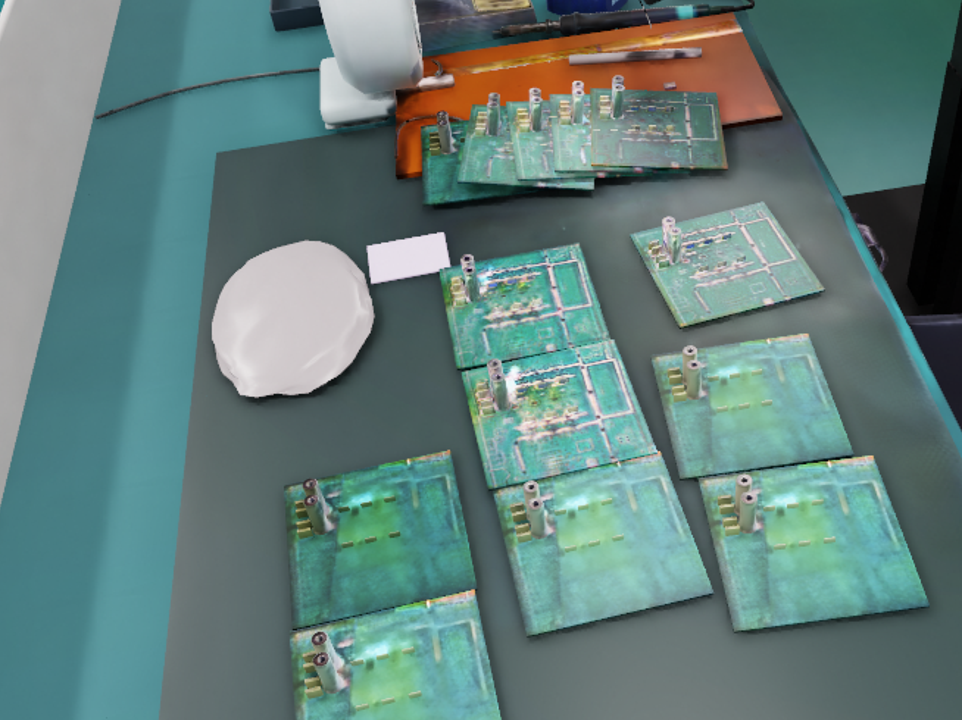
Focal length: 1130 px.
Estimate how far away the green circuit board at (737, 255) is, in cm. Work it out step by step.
True size ~ 12.1 cm
Edges: (653, 278), (791, 242)
Apparent size = sqrt((791 - 653)**2 + (278 - 242)**2) = 143 px
Depth = focal length * true size / apparent size = 1130 * 12.1 / 143 = 95.6 cm
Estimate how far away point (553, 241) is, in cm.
98.1
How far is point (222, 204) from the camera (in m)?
1.062
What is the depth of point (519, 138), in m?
1.050
